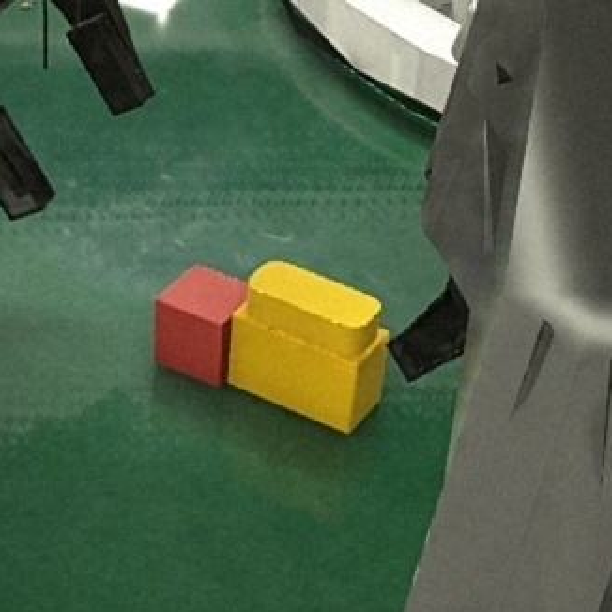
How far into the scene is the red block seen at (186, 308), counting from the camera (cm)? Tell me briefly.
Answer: I'd estimate 78.1 cm.
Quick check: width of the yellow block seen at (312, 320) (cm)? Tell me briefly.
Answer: About 7.1 cm, judging by the image.
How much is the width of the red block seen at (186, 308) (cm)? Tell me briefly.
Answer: It measures about 3.7 cm.
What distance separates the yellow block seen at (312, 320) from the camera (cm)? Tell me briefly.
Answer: Roughly 76.1 cm.
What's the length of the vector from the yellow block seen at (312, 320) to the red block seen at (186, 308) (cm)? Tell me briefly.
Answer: Around 6.1 cm, point to point.
